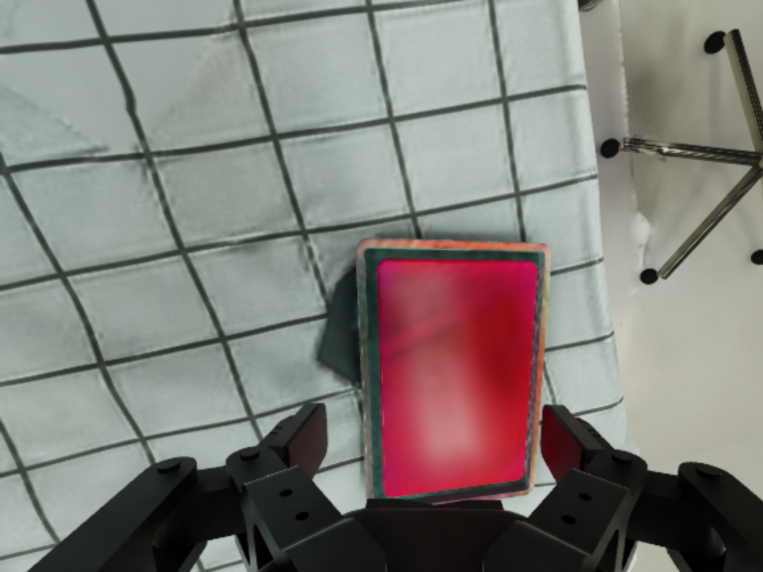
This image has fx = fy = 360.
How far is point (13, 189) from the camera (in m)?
0.133
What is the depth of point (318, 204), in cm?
15.4
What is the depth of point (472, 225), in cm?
16.4
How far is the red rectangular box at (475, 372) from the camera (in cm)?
16.4
